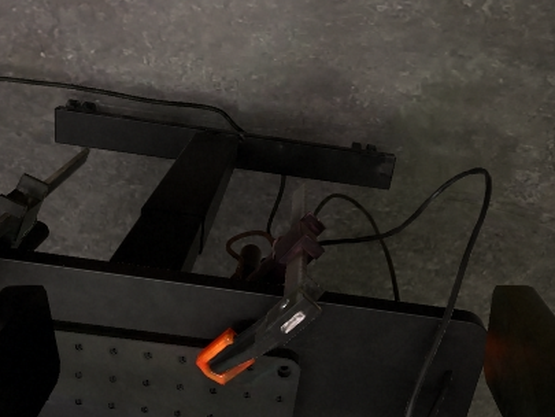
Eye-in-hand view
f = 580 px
the surface at [347, 163] camera depth = 1072 millimetres
the surface at [443, 375] camera depth = 446 millimetres
the surface at [60, 41] camera depth = 1096 millimetres
the surface at [70, 150] camera depth = 1178 millimetres
the surface at [236, 292] camera depth = 427 millimetres
